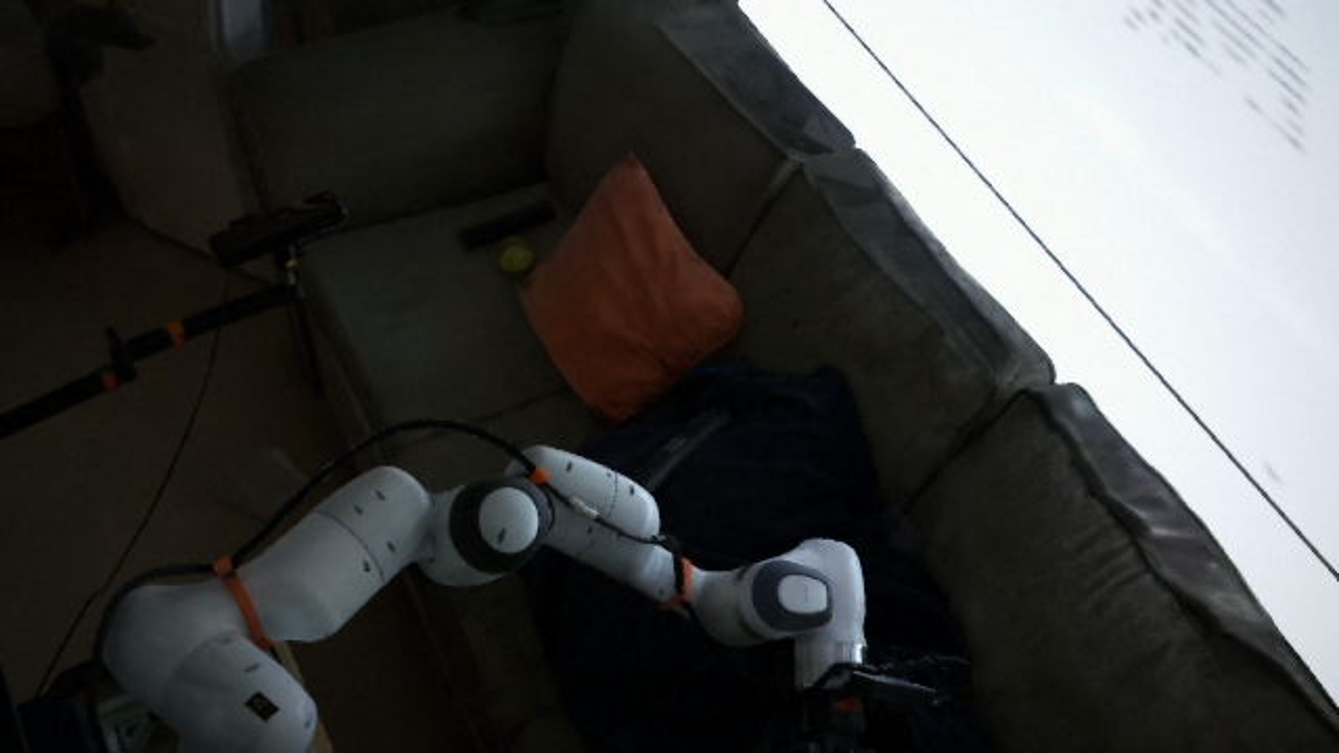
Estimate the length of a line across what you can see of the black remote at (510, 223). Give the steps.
Real size ~ 18.7 cm
Endpoints: (460, 242), (554, 208)
Size in the image = sqrt((554 - 460)**2 + (242 - 208)**2) = 100 px
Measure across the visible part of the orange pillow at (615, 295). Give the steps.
Real size ~ 29.4 cm
Endpoints: (546, 348), (688, 241)
Size in the image = sqrt((688 - 546)**2 + (348 - 241)**2) = 178 px
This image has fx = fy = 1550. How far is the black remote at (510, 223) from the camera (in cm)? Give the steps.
Depth = focal length * real size / size in the image = 1550 * 18.7 / 100 = 289.9 cm
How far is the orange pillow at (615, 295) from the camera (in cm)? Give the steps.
Depth = focal length * real size / size in the image = 1550 * 29.4 / 178 = 256.0 cm
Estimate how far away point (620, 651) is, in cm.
215.7
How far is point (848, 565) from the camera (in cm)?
190.8
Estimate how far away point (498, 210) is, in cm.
288.0
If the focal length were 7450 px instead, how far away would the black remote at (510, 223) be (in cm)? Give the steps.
Depth = focal length * real size / size in the image = 7450 * 18.7 / 100 = 1393.2 cm
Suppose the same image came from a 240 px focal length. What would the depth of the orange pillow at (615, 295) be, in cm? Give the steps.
Depth = focal length * real size / size in the image = 240 * 29.4 / 178 = 39.6 cm
